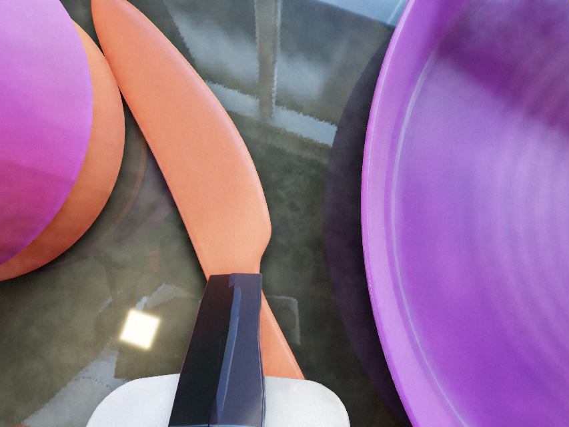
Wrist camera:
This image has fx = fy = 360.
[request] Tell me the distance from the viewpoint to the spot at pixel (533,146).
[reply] about 0.094m
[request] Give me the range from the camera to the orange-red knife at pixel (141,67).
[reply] about 0.090m
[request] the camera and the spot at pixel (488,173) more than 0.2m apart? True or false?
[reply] false
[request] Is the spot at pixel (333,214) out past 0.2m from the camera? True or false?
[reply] false
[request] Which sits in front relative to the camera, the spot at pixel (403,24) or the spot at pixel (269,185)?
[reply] the spot at pixel (403,24)
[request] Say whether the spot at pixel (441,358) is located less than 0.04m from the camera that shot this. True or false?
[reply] false
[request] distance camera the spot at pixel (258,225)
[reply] about 0.089m
